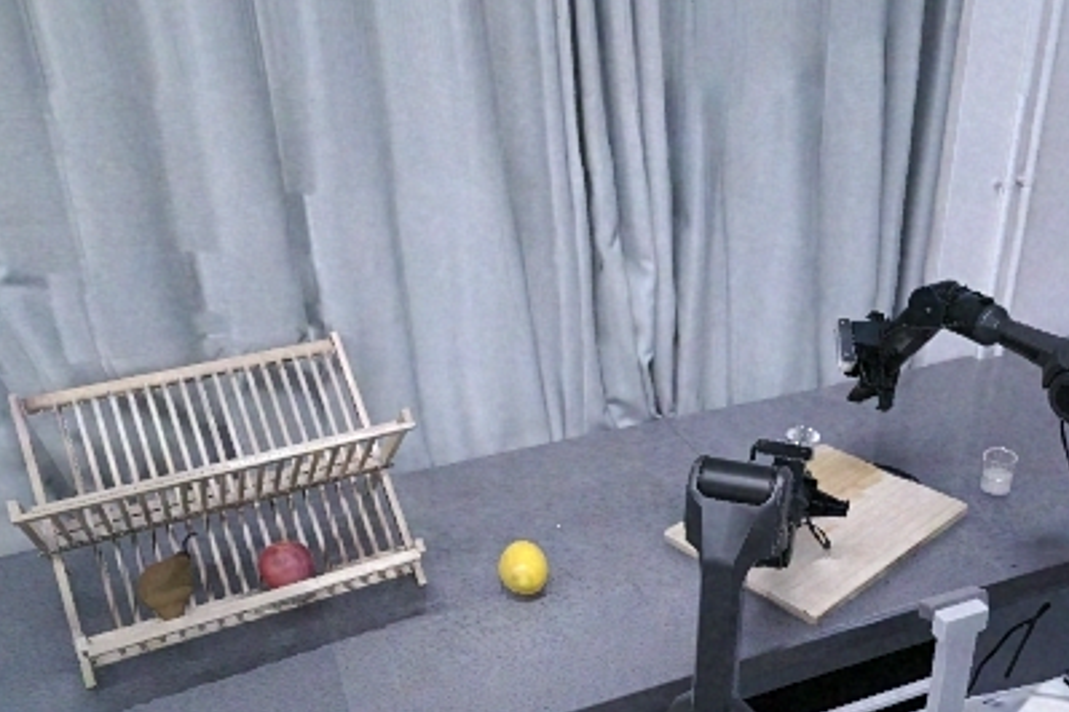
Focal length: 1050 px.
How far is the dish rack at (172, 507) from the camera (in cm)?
128.2
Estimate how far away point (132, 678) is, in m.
1.277
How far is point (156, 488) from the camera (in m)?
1.160
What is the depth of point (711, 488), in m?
1.024
